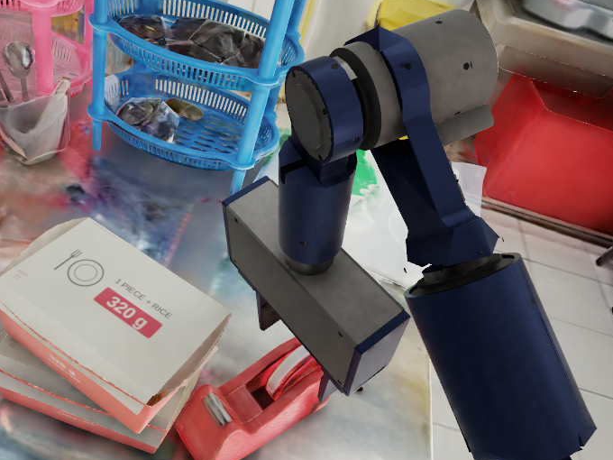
Q: Estimate how far from the lens the surface at (10, 3) is.
a) 14.8 cm
b) 67.4 cm
c) 6.9 cm
d) 31.6 cm
A: b
Q: what is distance of the food box @ (133, 326) to the camera
a) 43.8 cm
b) 87.0 cm
A: a
Q: What's the camera's distance to the surface at (336, 150)?
a) 26.3 cm
b) 61.9 cm
c) 95.0 cm
d) 40.3 cm
A: a
